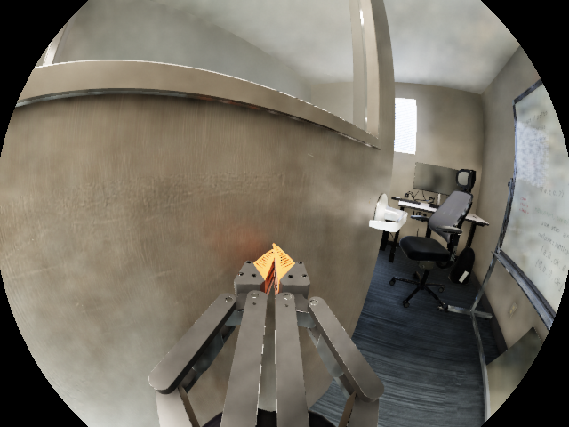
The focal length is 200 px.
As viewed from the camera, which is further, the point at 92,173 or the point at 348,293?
the point at 348,293

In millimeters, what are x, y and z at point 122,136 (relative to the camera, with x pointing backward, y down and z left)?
(-86, -46, 98)

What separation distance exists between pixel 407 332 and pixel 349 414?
5.375 ft

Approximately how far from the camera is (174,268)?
13.1 centimetres

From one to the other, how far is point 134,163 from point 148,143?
15 millimetres

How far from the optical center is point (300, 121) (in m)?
0.192

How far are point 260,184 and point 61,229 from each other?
16.1cm

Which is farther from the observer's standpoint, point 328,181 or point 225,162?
point 328,181

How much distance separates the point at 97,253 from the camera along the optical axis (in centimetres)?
8.6

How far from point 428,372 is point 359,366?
4.762ft

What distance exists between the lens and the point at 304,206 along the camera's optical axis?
0.746 feet

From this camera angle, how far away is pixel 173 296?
0.133 meters

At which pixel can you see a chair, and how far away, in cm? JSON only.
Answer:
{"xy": [420, 247], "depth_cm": 143.3}

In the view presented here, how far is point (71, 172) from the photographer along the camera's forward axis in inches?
2.60

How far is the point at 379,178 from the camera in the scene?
1.325 feet

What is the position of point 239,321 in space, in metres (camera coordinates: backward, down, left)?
(-0.121, 0.074, 0.031)

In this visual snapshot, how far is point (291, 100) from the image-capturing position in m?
0.166

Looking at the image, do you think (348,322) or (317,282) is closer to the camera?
(317,282)
